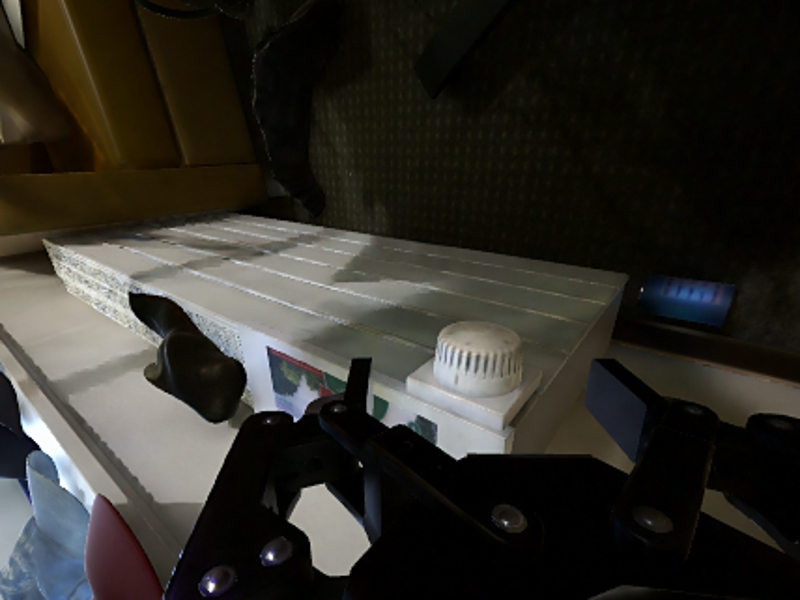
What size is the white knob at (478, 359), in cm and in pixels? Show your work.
Real size: about 5.8 cm
Endpoints: (435, 359), (521, 359)
Apparent size = 521 - 435 = 86 px
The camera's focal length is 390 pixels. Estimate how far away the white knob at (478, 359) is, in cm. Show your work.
Distance from the camera = focal length * real size / apparent size = 390 * 5.8 / 86 = 26.3 cm
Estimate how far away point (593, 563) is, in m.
0.068
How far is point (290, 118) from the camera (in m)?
1.045
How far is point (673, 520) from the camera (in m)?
0.068
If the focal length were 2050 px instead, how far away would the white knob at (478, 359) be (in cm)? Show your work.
Distance from the camera = focal length * real size / apparent size = 2050 * 5.8 / 86 = 138.3 cm
